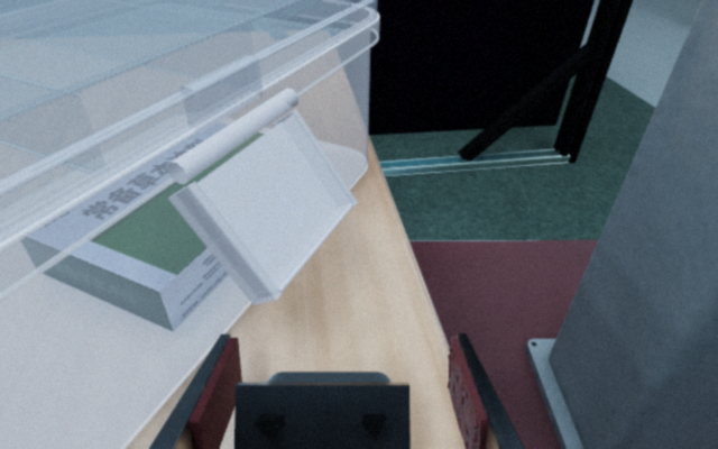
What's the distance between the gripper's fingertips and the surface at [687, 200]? 28.2 cm.
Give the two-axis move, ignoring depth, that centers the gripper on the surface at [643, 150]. 23.0 cm right, 4.3 cm up.
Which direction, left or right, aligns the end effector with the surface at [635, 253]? Right.
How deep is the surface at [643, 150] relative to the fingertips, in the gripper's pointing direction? 21.8 cm.
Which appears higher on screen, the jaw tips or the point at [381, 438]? The jaw tips.
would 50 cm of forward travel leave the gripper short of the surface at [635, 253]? No.
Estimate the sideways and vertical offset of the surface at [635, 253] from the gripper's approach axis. 23.0 cm right, 3.8 cm down.
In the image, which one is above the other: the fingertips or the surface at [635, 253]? The surface at [635, 253].
